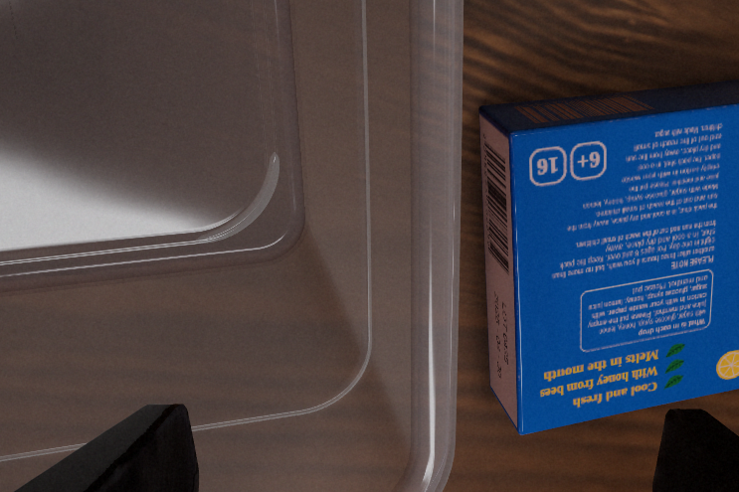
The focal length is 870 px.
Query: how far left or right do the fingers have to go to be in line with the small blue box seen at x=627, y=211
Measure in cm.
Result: right 4.5 cm
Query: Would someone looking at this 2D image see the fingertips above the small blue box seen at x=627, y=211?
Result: no
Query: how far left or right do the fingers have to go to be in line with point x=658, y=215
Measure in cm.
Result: right 5.3 cm
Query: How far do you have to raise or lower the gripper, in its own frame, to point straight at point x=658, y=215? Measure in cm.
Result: down 2.3 cm
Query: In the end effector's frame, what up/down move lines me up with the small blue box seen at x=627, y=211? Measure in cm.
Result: down 2.1 cm
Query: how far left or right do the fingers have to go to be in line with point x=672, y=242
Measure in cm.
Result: right 5.8 cm
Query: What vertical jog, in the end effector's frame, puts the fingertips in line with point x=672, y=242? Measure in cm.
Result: down 3.1 cm
